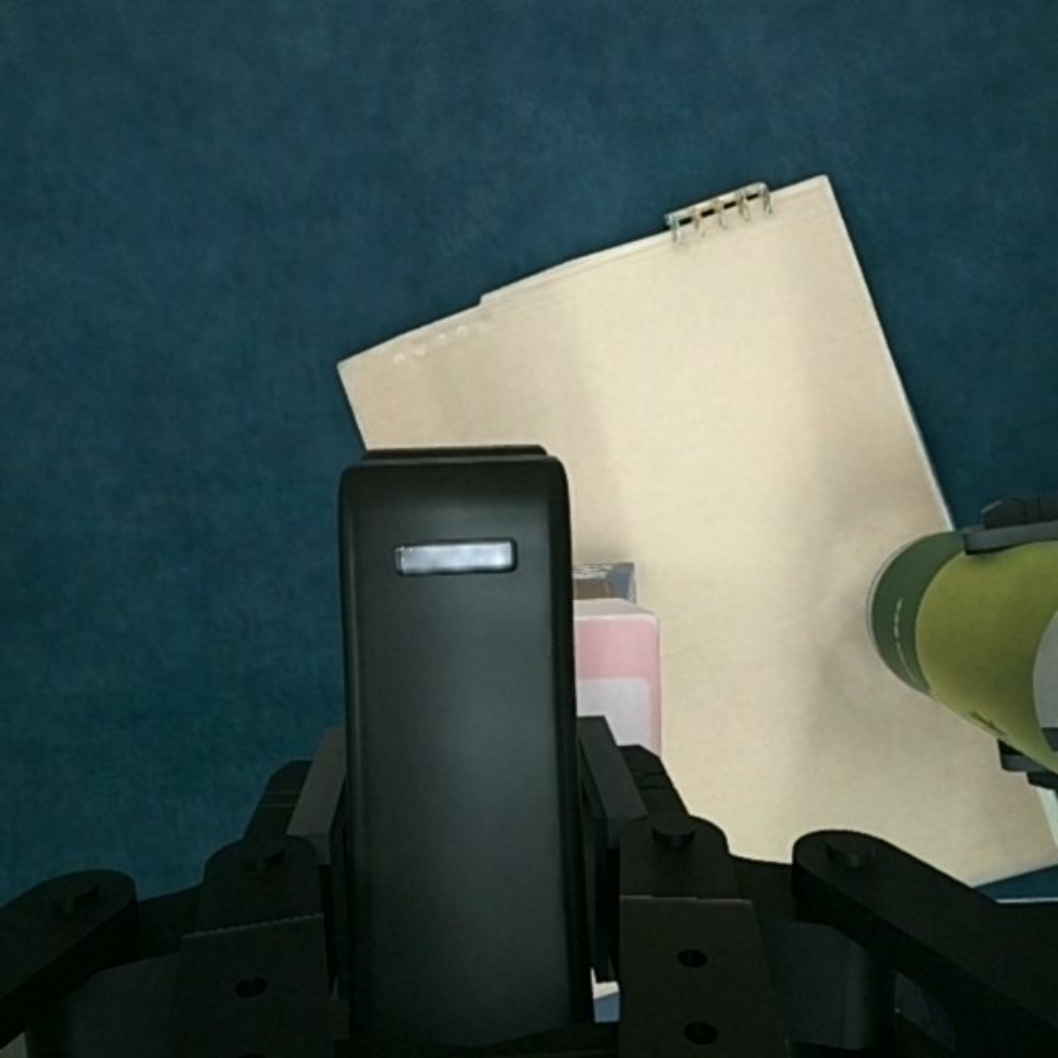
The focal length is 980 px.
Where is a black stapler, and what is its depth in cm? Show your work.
Position in the image: (438, 903)
Endpoints: (345, 748), (578, 743)
Size in the image = √((578 - 345)² + (748 - 743)²) = 233 px
Actual size ≈ 2.6 cm
Distance from the camera = focal length × actual size / size in the image = 980 × 2.6 / 233 = 10.9 cm
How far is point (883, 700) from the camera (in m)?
0.407
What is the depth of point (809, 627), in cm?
40.7
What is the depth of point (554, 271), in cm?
40.2
